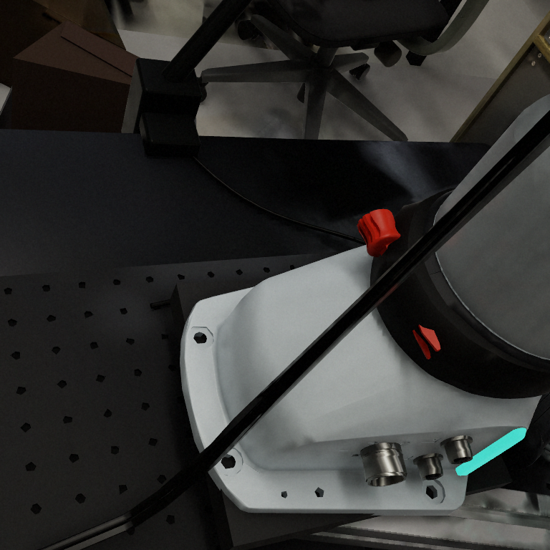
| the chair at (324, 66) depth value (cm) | 171.2 |
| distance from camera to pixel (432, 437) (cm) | 34.2 |
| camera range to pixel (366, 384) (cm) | 32.1 |
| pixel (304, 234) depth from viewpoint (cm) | 57.9 |
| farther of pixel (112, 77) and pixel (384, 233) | pixel (112, 77) |
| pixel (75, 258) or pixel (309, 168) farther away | pixel (309, 168) |
